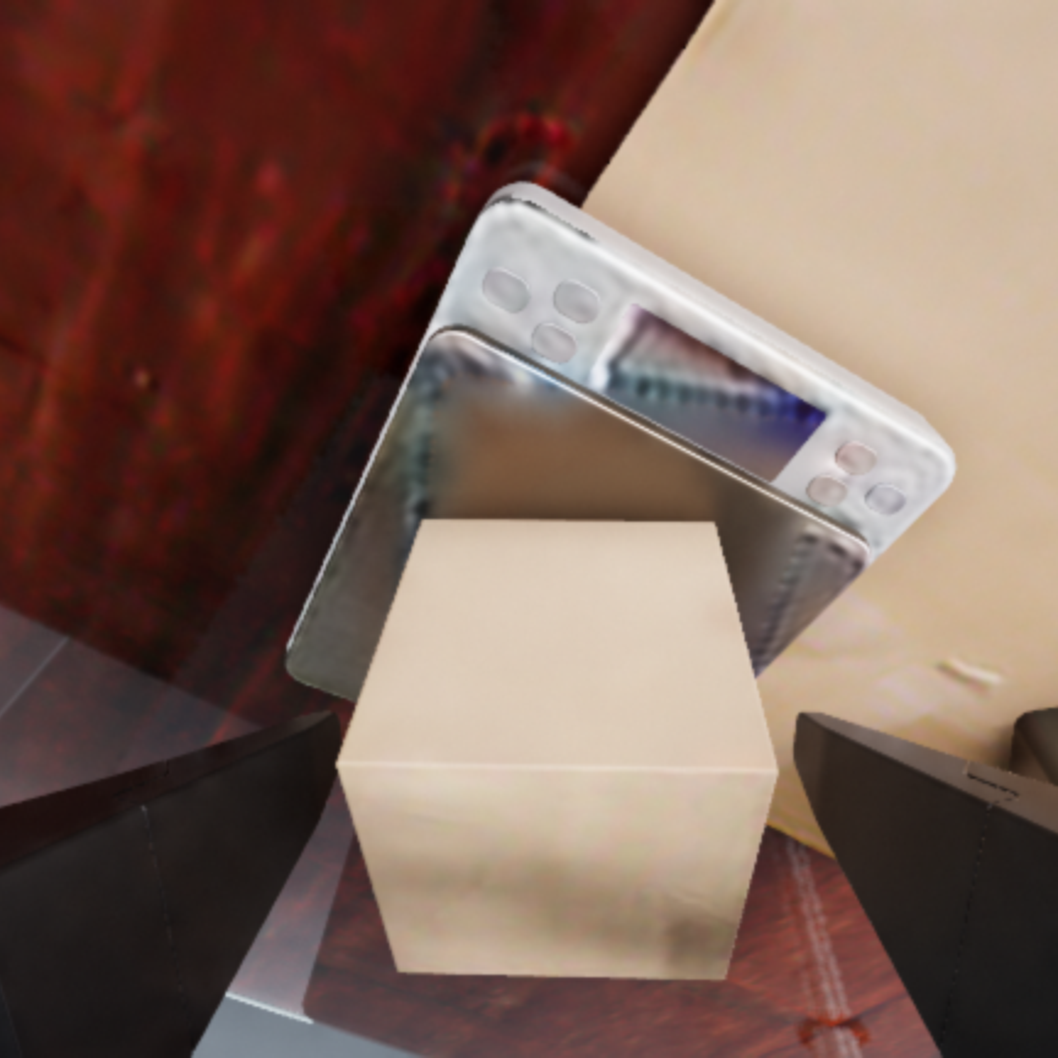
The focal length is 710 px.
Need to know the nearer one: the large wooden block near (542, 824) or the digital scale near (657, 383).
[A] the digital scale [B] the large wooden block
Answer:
[B]
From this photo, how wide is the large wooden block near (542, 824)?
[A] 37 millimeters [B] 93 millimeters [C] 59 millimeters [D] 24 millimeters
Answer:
[C]
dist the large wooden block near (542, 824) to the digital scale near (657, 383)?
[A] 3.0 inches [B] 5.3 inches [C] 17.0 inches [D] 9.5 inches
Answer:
[A]
